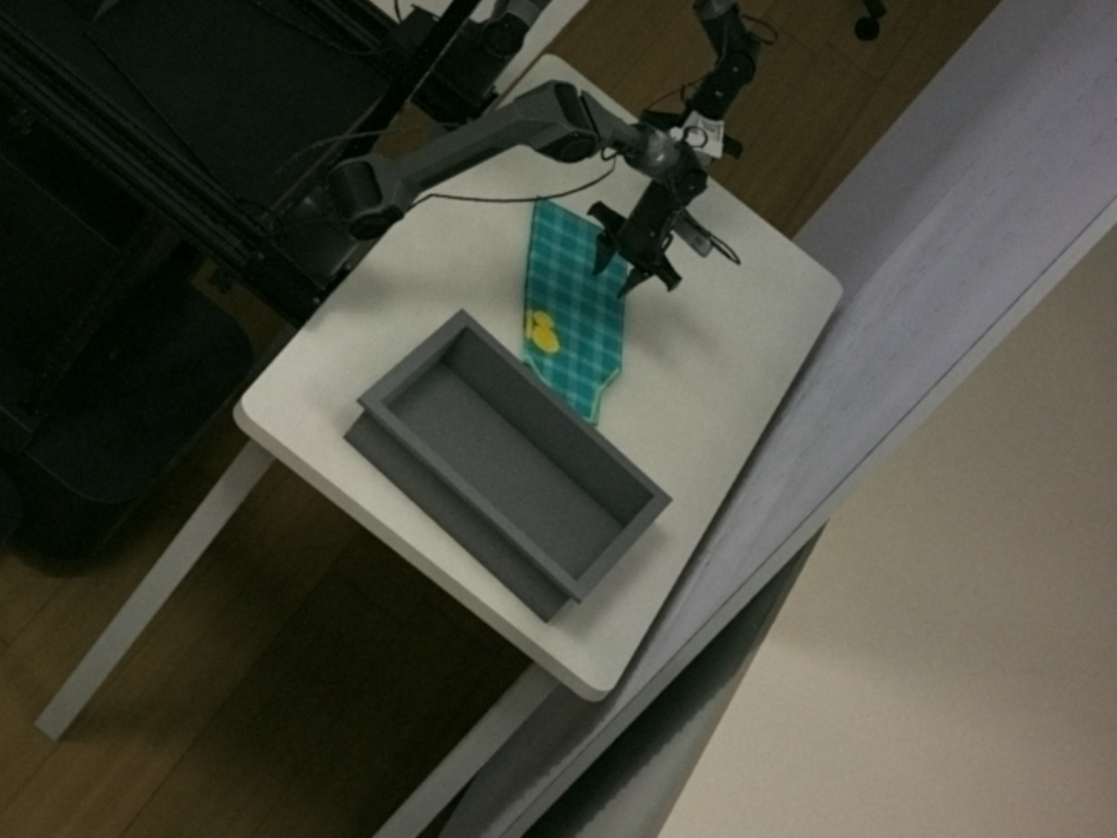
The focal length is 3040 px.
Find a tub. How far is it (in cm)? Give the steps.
Pixel: (513, 501)
Edges: (394, 366), (614, 565)
Apparent span = √((614 - 394)² + (565 - 366)²) = 297 px
Physical span ≈ 38.1 cm
Distance = focal length · physical span / apparent span = 3040 · 38.1 / 297 = 390.0 cm
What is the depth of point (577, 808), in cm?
414.6
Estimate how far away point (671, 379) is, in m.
4.366
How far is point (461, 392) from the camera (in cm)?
408.9
